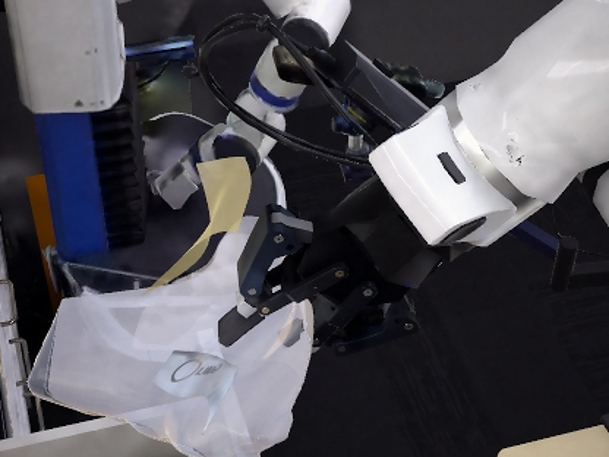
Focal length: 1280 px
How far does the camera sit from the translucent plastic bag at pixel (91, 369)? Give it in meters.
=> 0.88 meters
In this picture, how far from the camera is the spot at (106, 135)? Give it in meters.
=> 2.52 meters
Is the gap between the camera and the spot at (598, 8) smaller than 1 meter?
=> yes
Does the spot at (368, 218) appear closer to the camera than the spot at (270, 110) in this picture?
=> yes
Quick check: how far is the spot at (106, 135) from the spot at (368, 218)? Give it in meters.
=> 1.81 meters
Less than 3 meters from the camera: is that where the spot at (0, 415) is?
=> yes
